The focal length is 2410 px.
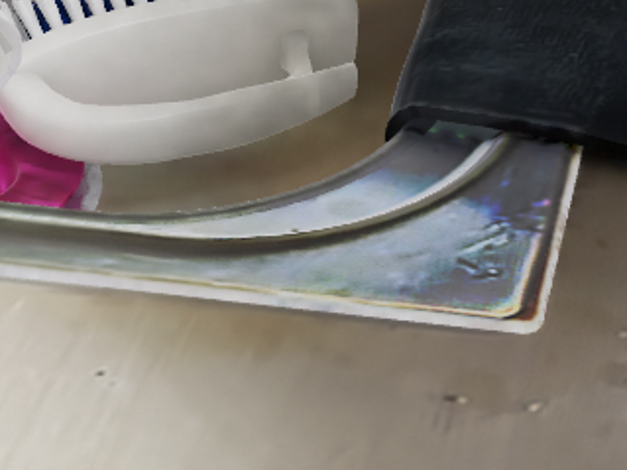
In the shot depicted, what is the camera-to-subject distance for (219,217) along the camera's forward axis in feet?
2.069

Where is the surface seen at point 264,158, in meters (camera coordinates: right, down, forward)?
(-0.019, -0.030, 0.945)

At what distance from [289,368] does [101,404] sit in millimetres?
46

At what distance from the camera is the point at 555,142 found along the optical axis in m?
0.649

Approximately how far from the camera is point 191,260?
1.985ft

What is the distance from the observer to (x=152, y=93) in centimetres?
95.2

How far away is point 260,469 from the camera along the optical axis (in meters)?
0.540

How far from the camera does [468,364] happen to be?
22.48 inches

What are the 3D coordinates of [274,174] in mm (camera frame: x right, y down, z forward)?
(-15, -24, 935)

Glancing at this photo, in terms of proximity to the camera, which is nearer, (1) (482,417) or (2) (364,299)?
(1) (482,417)

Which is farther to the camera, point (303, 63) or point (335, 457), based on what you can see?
point (303, 63)

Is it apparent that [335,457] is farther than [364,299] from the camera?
No

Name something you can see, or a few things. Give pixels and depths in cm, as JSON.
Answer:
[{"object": "white scrub brush", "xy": [101, 73], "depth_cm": 93.8}, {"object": "black cloth", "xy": [608, 2], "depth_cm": 70.4}]

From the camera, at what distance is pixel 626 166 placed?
64.2 cm

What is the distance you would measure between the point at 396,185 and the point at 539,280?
6.2cm

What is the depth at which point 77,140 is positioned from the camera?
35.72 inches

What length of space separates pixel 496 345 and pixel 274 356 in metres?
0.053

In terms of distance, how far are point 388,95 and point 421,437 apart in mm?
444
